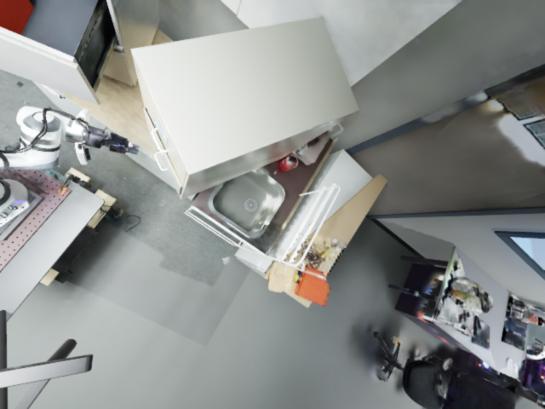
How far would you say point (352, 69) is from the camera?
1089mm

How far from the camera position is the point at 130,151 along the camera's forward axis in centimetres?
103.2

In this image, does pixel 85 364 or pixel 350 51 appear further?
pixel 350 51

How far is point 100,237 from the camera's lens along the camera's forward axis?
2.038m

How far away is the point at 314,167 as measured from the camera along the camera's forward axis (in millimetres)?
1804

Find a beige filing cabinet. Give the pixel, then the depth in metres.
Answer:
(256, 105), 0.831 metres

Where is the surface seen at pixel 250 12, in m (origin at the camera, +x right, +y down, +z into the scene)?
(-0.096, -0.848, 1.113)

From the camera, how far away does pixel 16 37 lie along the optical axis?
2.331ft

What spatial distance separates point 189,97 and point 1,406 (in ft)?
3.397

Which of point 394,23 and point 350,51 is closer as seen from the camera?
point 394,23

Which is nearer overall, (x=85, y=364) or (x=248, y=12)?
(x=85, y=364)

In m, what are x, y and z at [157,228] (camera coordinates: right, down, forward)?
(-0.998, 0.211, 2.196)

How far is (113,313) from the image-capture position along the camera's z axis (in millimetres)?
2030

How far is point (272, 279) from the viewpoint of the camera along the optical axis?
1.593 metres

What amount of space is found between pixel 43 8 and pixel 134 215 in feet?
4.817

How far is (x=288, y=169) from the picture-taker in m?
1.678

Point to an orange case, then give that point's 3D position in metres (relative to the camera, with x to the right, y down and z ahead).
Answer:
(318, 285), at (0.308, 0.549, 1.702)

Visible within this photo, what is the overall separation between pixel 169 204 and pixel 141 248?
43.0cm

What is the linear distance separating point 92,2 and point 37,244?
3.584 feet
